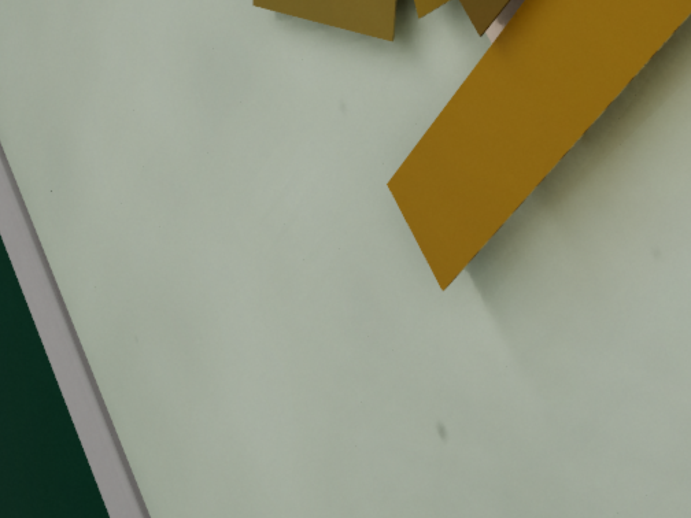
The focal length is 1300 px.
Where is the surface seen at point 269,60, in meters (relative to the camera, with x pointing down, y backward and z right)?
(-0.047, -0.308, -0.018)

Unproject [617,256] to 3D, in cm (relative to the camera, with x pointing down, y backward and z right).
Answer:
(0.0, -22.6, 4.8)

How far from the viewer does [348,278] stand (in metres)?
0.294

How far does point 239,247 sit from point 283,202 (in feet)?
0.083

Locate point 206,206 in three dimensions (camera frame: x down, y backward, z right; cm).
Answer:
(-1.4, -34.2, -3.6)

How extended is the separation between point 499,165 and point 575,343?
3.8 centimetres

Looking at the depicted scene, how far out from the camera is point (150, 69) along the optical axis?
14.05 inches

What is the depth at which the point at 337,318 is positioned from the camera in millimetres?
300

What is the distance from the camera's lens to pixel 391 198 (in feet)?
0.907

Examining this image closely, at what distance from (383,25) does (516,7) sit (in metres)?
0.038

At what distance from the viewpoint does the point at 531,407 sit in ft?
0.819

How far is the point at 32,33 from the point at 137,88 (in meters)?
0.072

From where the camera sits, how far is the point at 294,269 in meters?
0.312

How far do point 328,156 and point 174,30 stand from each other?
0.242 feet

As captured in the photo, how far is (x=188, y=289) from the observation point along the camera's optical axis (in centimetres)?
35.7

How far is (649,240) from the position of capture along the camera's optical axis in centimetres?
21.9

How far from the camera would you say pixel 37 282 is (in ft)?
1.420

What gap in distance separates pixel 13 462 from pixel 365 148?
27.7 centimetres
